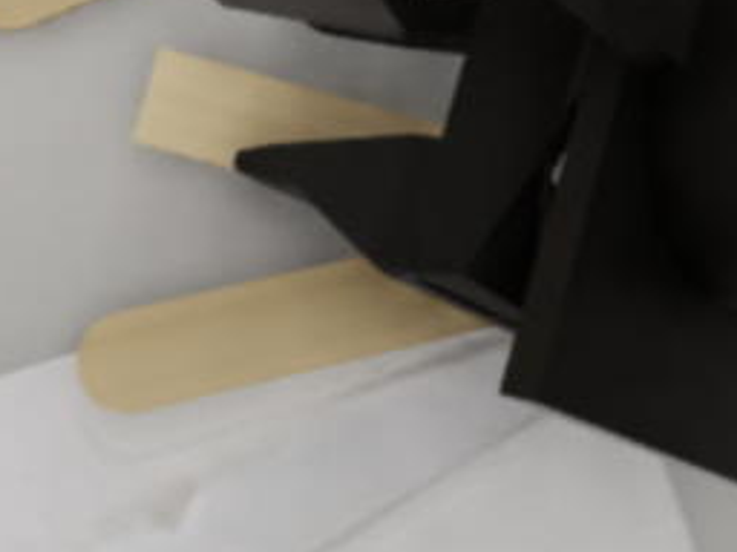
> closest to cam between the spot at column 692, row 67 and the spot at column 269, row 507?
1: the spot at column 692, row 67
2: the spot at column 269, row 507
1
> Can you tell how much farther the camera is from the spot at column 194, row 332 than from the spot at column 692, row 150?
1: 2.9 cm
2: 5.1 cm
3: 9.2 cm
3
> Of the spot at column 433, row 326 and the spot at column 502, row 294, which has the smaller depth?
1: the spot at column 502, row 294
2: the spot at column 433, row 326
1
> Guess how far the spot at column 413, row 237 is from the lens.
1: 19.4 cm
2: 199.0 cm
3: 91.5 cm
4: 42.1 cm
1
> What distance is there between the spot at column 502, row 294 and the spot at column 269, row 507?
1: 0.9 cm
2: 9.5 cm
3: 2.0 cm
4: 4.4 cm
2
